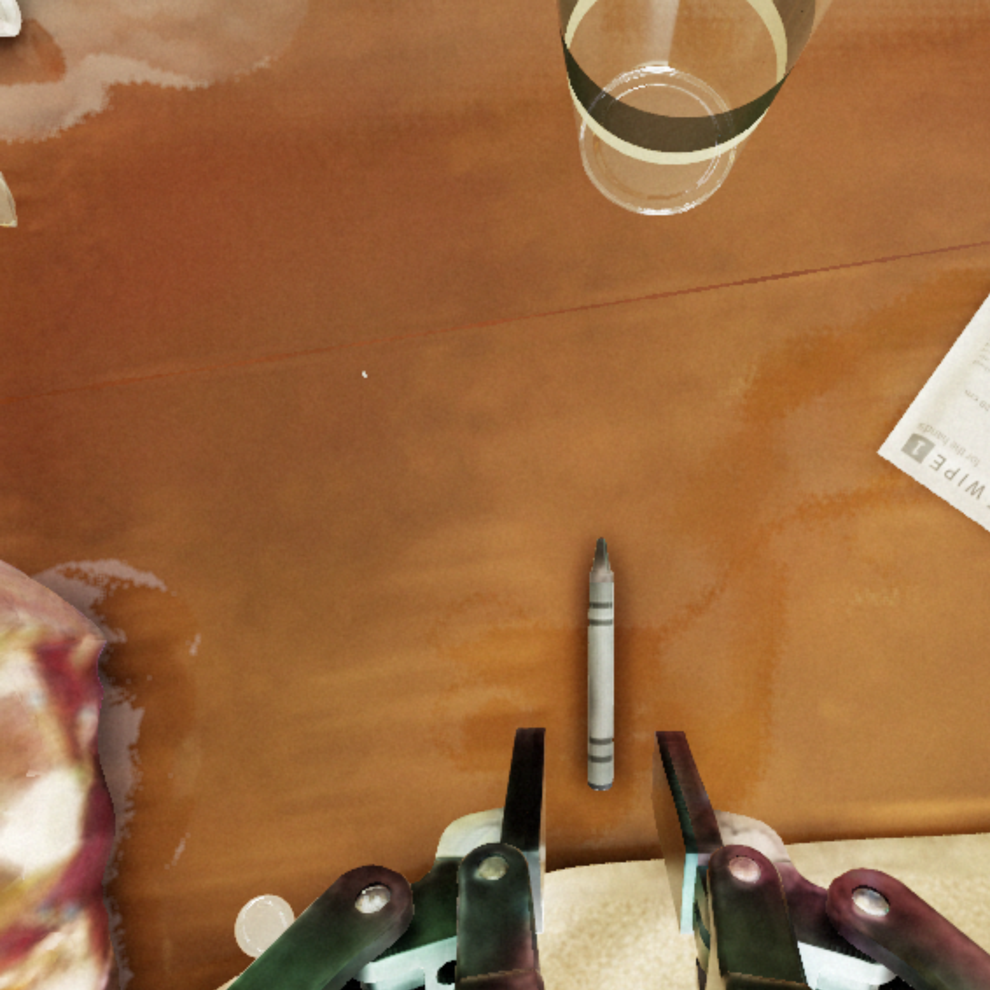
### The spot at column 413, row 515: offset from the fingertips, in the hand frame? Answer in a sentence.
It needs 6.0 cm to the left, 4.5 cm up and 7.5 cm forward.

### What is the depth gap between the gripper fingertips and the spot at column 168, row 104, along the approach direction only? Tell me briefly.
13.7 cm from the fingertips.

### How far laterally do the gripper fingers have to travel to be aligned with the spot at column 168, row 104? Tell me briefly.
Best guess: 15.6 cm to the left.

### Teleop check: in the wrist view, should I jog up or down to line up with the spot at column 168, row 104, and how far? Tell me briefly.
Around 18.7 cm up, I think.

